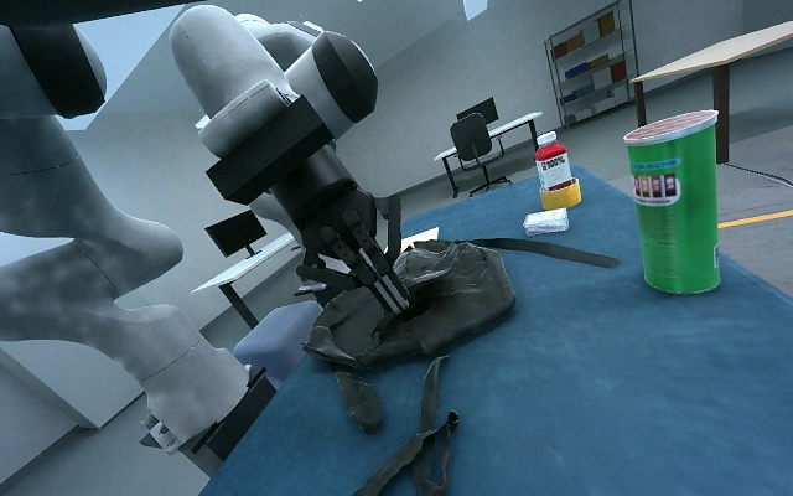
Query: Give an estimate of the distance between the green chip can located at (663, 187) and the yellow tape roll located at (570, 196). Answer in inches. Answer in a sentence.
Result: That's roughly 15.5 inches.
Query: Give an estimate of the distance between the dark backpack located at (472, 292) and the red bottle located at (552, 177). Answer in inches. Answer in a sentence.
Result: That's roughly 16.1 inches.
Query: The red bottle located at (552, 177), length end to end in inches? Tell me briefly.
Result: Approximately 4.7 inches.
Query: Which is further off, the dark backpack located at (472, 292) or the yellow tape roll? Answer in a sentence.
Result: The yellow tape roll is more distant.
Query: Pick the farther one: the green chip can located at (663, 187) or the red bottle located at (552, 177). Answer in a sentence.
Result: The red bottle is farther.
